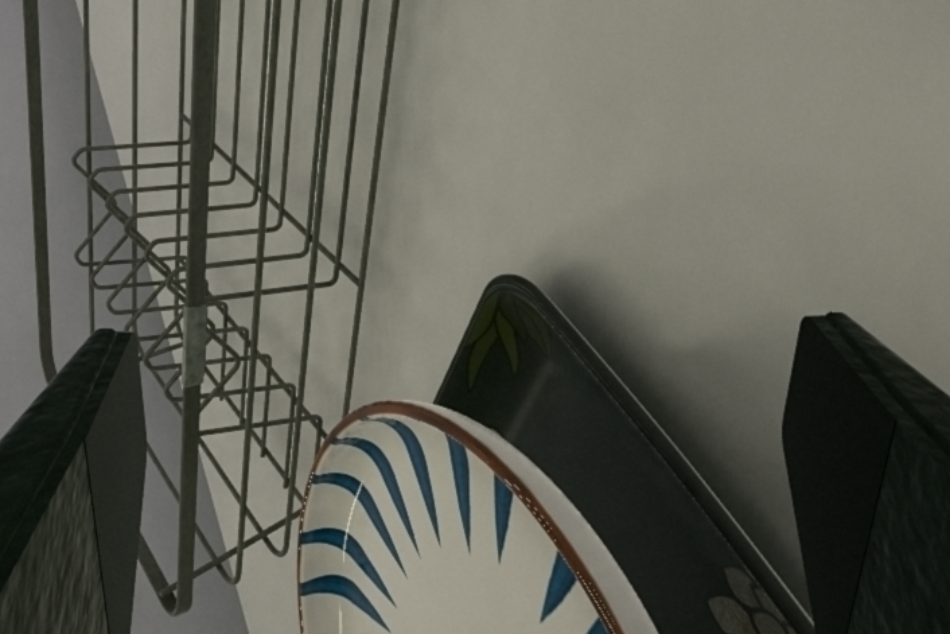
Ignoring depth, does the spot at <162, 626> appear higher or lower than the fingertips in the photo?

lower

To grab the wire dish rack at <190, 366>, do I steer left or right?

left

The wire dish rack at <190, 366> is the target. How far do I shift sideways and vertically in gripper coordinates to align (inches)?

3.4 in to the left, 7.2 in down

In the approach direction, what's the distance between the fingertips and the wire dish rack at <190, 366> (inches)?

12.5 in

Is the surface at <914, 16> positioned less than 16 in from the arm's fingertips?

yes

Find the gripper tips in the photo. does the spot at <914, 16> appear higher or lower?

higher

